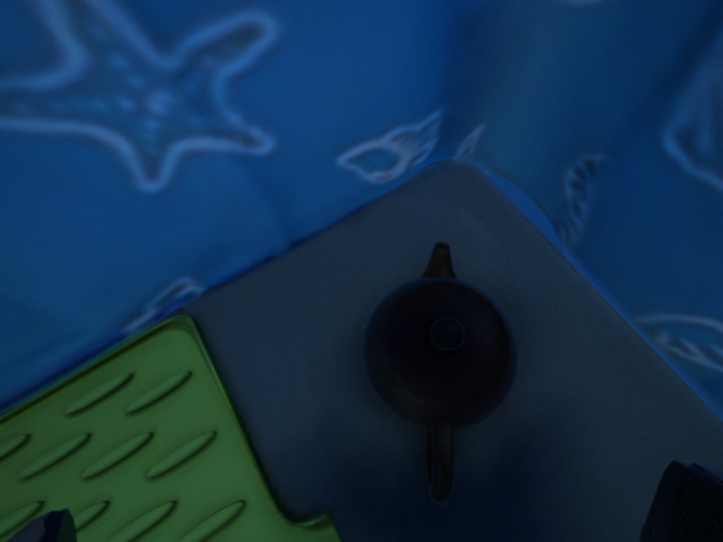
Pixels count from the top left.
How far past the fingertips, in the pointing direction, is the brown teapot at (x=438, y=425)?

About 62 mm, forward only.

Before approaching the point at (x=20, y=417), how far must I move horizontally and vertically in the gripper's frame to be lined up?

Move 212 mm left and 60 mm down.

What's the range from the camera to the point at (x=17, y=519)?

Close to 187 mm.

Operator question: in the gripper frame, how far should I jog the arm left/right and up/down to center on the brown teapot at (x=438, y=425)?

Shift 35 mm right and 28 mm down.

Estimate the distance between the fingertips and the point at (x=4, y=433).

255 mm from the fingertips.

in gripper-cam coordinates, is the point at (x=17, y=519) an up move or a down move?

Down.

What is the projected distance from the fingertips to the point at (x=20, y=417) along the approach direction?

117 mm from the fingertips.

